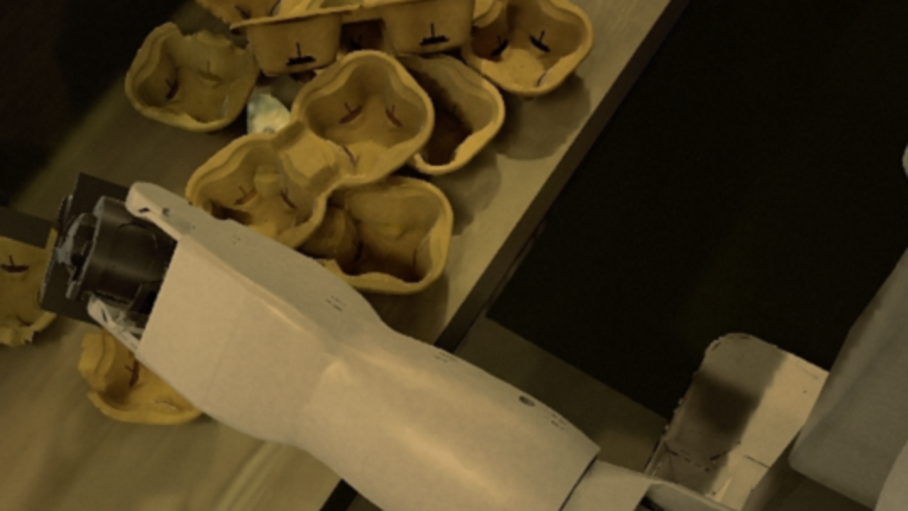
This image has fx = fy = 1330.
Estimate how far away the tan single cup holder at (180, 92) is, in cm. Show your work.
Real size ~ 10.9 cm
Edge pixels: (135, 59), (250, 97)
Apparent size = sqrt((250 - 135)**2 + (97 - 59)**2) = 121 px
Depth = focal length * real size / apparent size = 1330 * 10.9 / 121 = 119.8 cm
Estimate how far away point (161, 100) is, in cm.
118.4
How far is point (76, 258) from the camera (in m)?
0.82
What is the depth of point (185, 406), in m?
1.08
